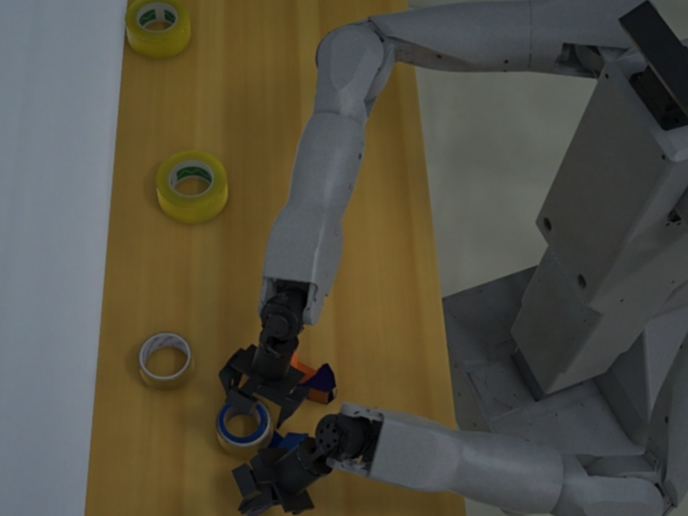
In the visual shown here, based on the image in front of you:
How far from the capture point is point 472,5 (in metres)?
1.565

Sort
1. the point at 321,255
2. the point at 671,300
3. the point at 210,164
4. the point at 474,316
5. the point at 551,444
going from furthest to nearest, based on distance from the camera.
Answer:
the point at 474,316, the point at 551,444, the point at 671,300, the point at 210,164, the point at 321,255

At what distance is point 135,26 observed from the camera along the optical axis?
1963mm

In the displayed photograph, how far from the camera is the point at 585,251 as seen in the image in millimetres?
1601

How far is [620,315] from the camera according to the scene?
1783 mm

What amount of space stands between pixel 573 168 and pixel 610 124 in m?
0.149

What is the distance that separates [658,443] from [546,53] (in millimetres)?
619

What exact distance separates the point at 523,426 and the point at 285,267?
0.907 metres

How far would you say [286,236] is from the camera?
1476 mm

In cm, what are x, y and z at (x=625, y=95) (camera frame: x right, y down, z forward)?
(38.9, -22.5, 136.4)

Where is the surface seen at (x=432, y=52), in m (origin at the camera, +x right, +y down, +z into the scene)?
(0.144, -0.334, 1.588)

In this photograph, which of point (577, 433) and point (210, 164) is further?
point (577, 433)

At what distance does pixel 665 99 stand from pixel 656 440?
50.5cm

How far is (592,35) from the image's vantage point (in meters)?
1.518

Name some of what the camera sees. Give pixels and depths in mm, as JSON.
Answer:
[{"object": "yellow tape roll", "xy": [191, 208], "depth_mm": 1756}]

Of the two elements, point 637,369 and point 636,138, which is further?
point 637,369

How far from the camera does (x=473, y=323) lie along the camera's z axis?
2269mm

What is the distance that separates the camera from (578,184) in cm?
155.6
